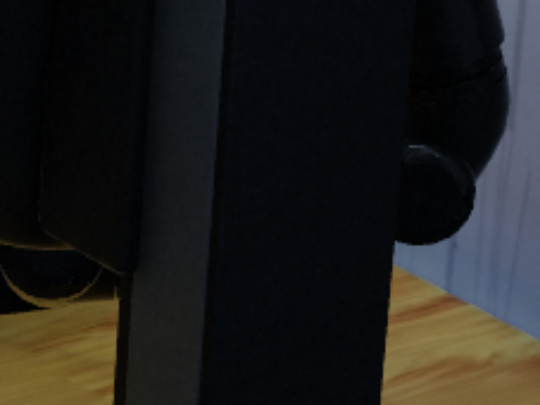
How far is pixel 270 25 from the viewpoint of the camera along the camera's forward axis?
231.1 cm

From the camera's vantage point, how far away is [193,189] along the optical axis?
92.42 inches

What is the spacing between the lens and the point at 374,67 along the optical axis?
237.8 centimetres

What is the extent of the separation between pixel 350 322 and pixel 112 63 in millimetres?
226

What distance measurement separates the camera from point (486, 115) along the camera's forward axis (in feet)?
8.804

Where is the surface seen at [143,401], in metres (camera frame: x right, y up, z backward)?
(-0.077, -0.122, -2.428)

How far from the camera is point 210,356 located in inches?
93.40

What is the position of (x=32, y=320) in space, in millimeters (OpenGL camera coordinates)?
(-185, -91, -3066)

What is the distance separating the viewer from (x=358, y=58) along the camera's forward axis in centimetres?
236.6

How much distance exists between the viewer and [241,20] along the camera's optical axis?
2.295m

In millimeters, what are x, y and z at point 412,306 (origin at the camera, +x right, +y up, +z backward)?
(114, -82, -3145)

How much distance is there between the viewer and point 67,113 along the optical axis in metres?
2.408

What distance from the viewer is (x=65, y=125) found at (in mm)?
2413
